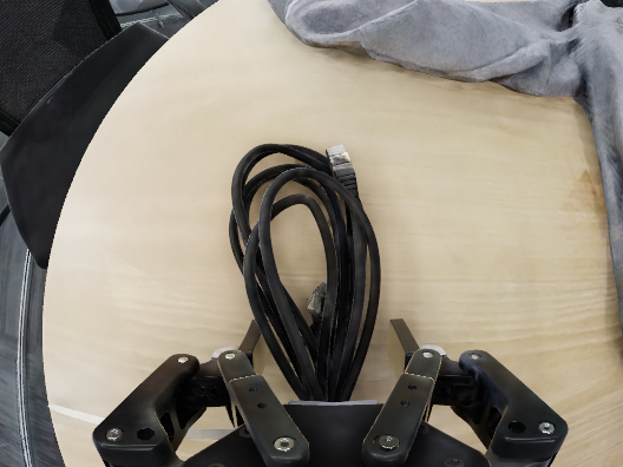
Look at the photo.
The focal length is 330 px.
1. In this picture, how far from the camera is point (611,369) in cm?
16.6 centimetres.
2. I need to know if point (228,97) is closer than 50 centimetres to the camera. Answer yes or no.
Yes.
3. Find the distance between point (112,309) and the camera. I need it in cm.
18.7 centimetres.
